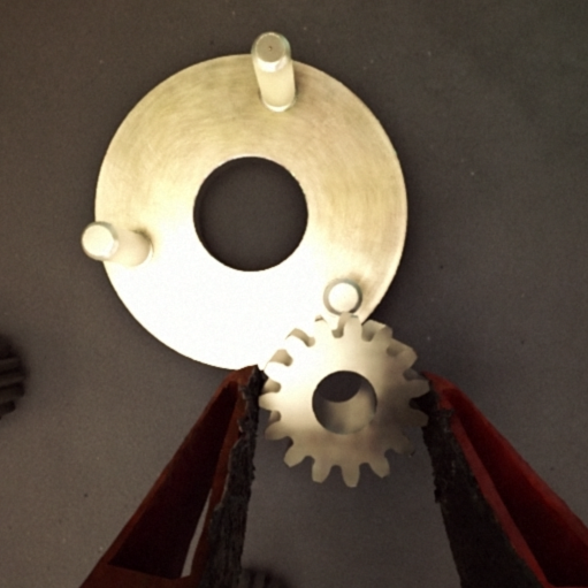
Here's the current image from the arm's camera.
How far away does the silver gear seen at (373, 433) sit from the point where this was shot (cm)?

approx. 8.1 cm

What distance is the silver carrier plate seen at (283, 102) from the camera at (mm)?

approx. 151 mm

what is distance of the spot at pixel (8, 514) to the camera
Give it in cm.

approx. 16.7 cm

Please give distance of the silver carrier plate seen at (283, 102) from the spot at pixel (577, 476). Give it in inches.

approx. 8.4 in

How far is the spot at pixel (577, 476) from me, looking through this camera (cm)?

approx. 14.8 cm

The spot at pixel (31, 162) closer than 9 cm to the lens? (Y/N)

N

